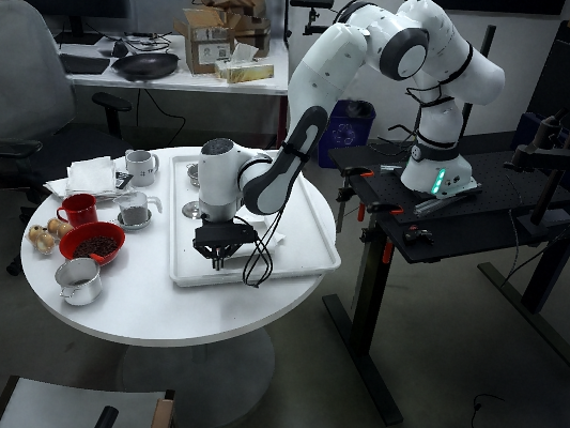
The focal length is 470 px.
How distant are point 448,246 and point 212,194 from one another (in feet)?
2.113

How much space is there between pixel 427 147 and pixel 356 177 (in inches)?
10.49

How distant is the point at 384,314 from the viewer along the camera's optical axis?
2103 millimetres

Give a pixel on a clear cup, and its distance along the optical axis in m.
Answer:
(138, 202), 1.378 m

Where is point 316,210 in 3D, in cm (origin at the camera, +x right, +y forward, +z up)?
(9.4, 143.4, 1.1)

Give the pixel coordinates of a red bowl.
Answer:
[80,231]

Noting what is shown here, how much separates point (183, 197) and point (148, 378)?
746 mm

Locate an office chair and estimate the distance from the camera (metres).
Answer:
[21, 122], 2.114 metres

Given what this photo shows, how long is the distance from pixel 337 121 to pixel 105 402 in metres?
2.095

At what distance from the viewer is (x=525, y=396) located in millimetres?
1811

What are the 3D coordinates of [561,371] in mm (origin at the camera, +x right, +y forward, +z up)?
(1112, 1914, -634)

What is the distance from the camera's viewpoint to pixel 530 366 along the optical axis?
1925 mm

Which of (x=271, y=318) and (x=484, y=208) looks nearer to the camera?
(x=271, y=318)

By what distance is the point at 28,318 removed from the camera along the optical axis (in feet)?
6.418

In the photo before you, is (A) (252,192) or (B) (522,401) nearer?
(A) (252,192)

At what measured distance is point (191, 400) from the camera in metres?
1.687

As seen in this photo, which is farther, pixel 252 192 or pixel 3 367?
pixel 3 367

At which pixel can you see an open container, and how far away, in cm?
[83, 272], 115.9 cm

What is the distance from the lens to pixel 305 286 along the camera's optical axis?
1208mm

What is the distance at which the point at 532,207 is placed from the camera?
1.416 metres

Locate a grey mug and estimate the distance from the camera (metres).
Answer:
(140, 165), 1.480 metres

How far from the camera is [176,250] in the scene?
127.3cm
